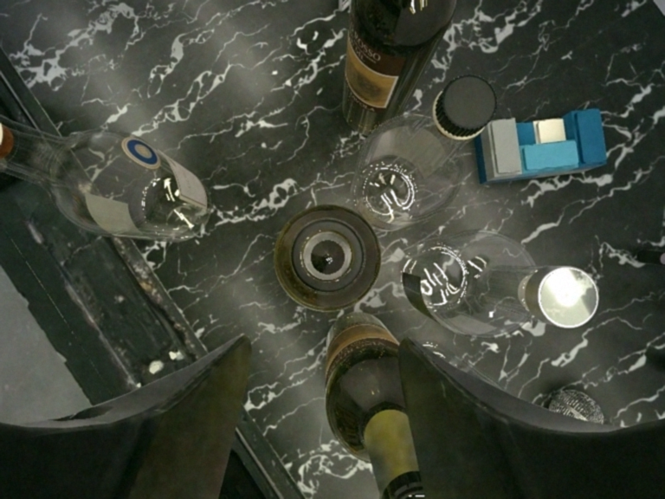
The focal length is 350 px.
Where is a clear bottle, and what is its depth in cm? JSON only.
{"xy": [491, 281], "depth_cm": 24.3}
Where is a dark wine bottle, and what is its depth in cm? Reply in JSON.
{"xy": [327, 249], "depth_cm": 39.7}
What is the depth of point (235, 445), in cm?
41.8
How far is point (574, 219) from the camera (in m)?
0.430
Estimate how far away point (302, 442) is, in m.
0.418
